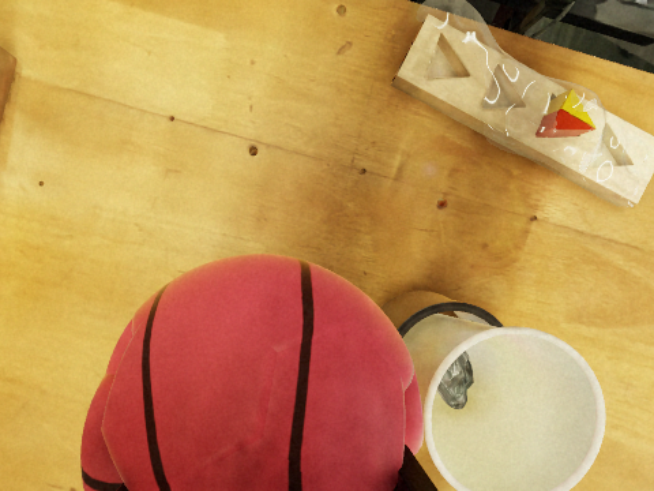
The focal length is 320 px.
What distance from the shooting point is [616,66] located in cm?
29.9

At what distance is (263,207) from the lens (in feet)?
0.829

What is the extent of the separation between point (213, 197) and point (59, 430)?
218mm

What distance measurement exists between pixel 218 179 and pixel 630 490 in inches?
16.78

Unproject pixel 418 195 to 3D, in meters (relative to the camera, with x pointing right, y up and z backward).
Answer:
(0.072, 0.040, -0.273)

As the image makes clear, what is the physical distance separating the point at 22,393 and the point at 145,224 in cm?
16.2

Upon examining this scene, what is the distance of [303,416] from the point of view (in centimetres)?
7.4

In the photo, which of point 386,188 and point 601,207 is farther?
point 601,207

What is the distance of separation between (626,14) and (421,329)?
0.489m

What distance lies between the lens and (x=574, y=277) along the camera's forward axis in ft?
0.967

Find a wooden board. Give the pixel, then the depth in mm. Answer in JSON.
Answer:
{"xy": [491, 97], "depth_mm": 264}

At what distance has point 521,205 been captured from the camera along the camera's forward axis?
0.287 m

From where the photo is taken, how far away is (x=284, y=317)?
8.5 cm

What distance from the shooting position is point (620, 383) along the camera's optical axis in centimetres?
30.2

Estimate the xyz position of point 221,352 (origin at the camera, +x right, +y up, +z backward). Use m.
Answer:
(-0.026, -0.026, -0.076)

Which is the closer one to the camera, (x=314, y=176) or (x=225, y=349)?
(x=225, y=349)

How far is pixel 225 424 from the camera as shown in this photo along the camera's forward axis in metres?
0.069

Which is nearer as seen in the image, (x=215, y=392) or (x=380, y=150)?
(x=215, y=392)
